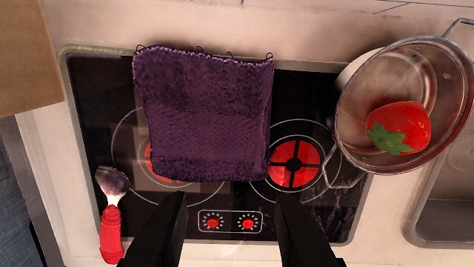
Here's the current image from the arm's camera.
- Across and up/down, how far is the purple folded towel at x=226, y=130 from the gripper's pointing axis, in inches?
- It's 0.3 inches to the left and 1.0 inches up in the gripper's frame.
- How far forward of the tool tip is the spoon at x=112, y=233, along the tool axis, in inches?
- Something like 2.0 inches.
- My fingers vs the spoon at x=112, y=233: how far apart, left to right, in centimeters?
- It's 12.1 centimeters to the left.
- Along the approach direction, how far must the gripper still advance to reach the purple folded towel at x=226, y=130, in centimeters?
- 6.1 centimeters or so.
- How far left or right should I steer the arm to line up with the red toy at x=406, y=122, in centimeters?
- Best guess: 12.0 centimeters to the right.
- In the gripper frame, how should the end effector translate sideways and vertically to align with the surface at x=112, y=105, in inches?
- The alignment correction needed for the surface at x=112, y=105 in the gripper frame is 4.0 inches to the left and 1.7 inches up.
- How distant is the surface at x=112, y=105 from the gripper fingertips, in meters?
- Estimated at 0.132 meters.
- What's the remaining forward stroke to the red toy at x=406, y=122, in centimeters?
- Something like 3.9 centimeters.
